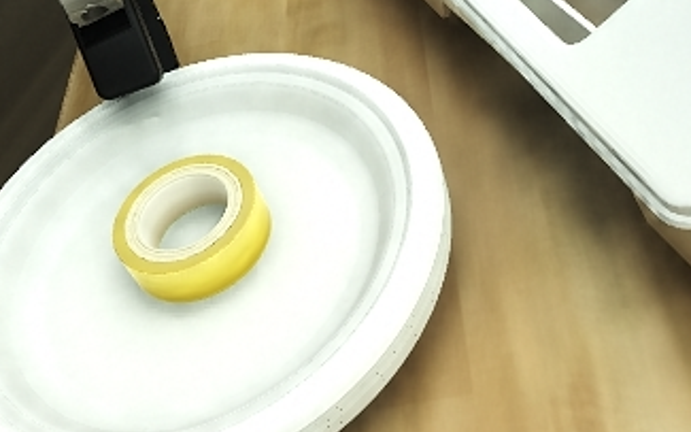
The additional distance from the camera to the spot at <409, 143>, beyond the spot at <628, 160>, is 5.3 cm.
The additional distance from the camera to the spot at <228, 228>, beyond the spot at <632, 43>, is 3.9 cm.
The additional distance from the camera to the spot at <271, 28>, beyond the spot at <581, 233>, is 10.3 cm.
